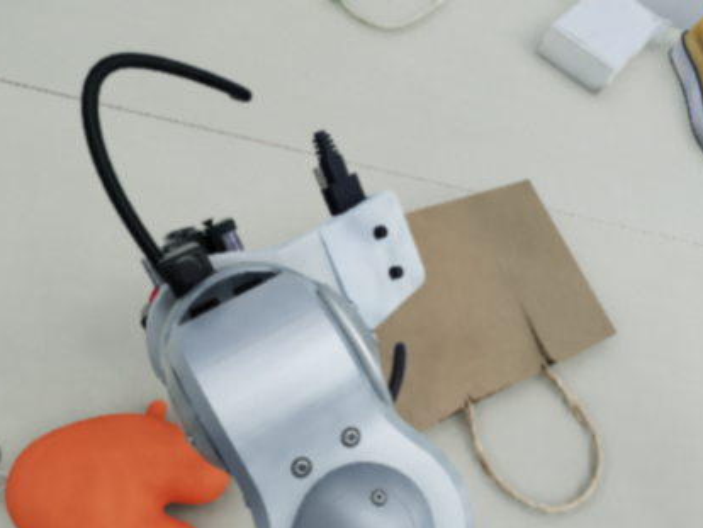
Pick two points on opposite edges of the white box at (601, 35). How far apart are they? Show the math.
Physical span ≈ 9.5 cm
Edge pixels: (575, 5), (626, 64)
Span in the image = √((626 - 575)² + (64 - 5)²) = 78 px
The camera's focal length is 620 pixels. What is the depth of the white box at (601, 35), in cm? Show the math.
Distance = focal length × physical span / span in the image = 620 × 9.5 / 78 = 75.5 cm
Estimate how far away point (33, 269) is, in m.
0.411
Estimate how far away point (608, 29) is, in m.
0.712
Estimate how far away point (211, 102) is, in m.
0.534
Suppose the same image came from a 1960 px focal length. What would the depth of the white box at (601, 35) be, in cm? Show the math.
Distance = focal length × physical span / span in the image = 1960 × 9.5 / 78 = 238.7 cm
